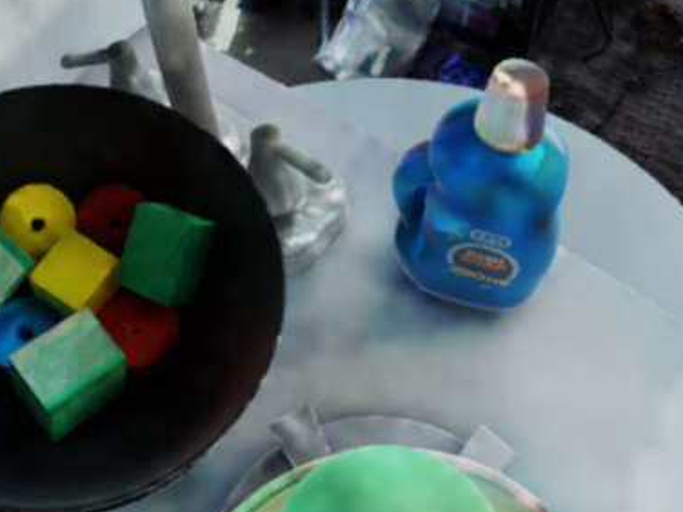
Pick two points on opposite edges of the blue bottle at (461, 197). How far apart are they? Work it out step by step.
Actual size ≈ 6.9 cm
Endpoints: (392, 180), (562, 223)
Size in pixels = √((562 − 392)² + (223 − 180)²) = 175 px
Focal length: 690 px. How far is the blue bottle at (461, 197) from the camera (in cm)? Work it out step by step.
Distance from the camera = focal length × actual size ÷ size in pixels = 690 × 6.9 ÷ 175 = 27.2 cm
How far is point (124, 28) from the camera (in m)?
0.40
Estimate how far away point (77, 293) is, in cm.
25.9
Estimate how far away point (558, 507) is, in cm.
26.6
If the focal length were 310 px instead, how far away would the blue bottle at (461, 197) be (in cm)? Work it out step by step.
Distance from the camera = focal length × actual size ÷ size in pixels = 310 × 6.9 ÷ 175 = 12.2 cm
